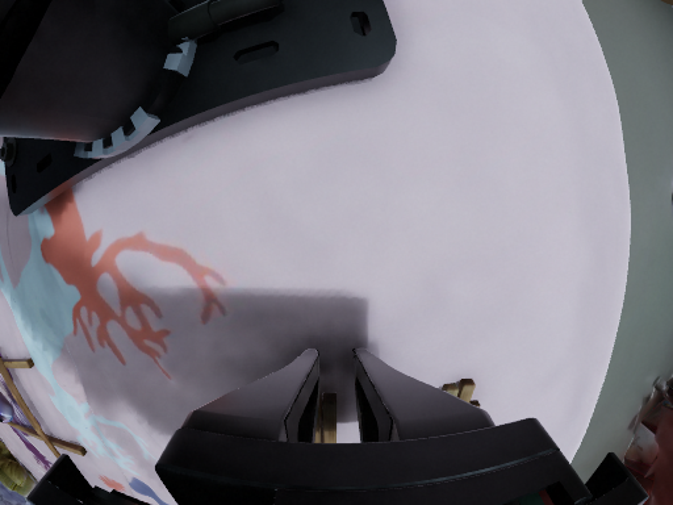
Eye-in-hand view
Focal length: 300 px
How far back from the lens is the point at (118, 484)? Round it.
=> about 7 inches
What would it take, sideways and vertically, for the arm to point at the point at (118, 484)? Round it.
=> left: 8 inches / down: 7 inches
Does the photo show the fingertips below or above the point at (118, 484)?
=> above
